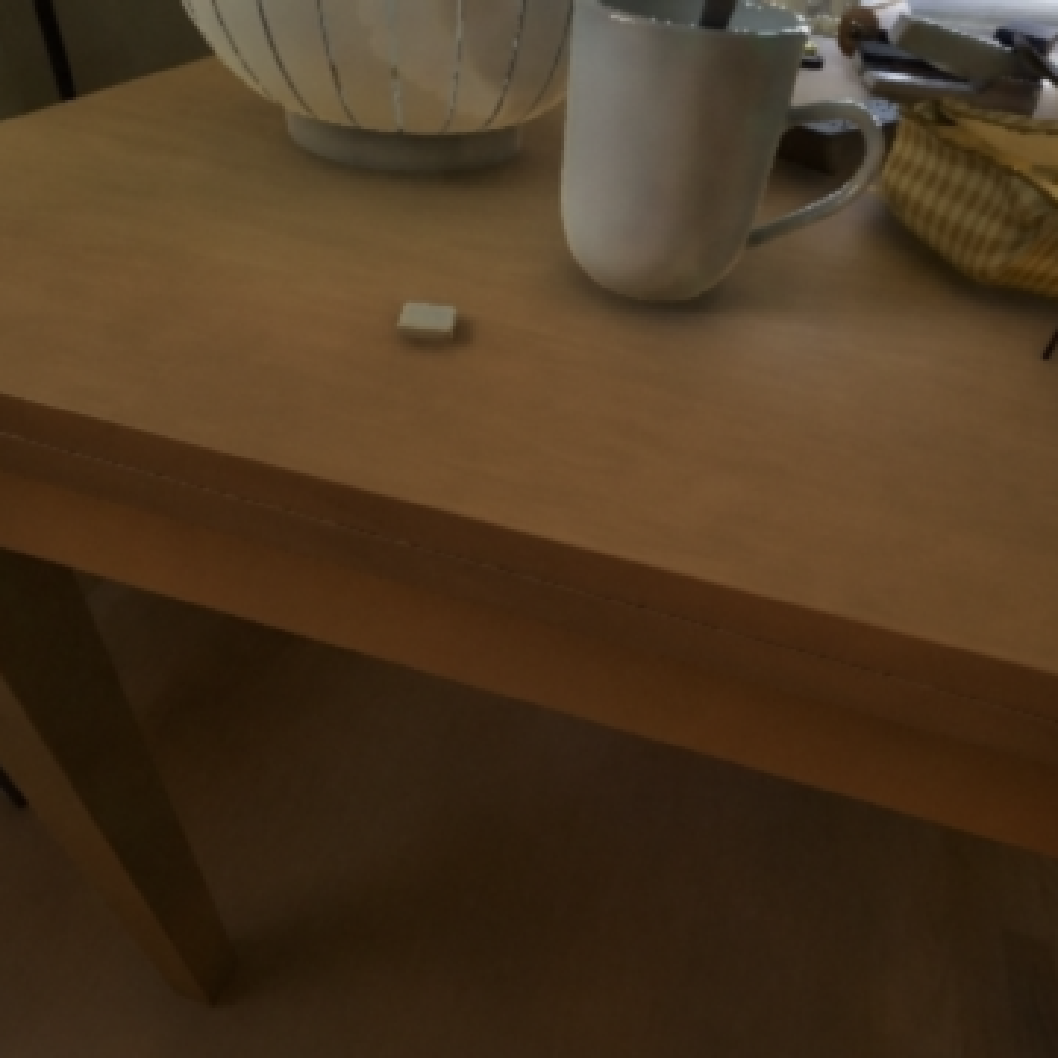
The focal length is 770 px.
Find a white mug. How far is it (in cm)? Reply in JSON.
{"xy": [645, 136], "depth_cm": 26.3}
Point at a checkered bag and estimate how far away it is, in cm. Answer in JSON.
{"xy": [924, 174], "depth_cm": 37.7}
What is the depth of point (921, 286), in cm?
36.0
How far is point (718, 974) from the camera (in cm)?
84.0
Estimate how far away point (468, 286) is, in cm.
31.0
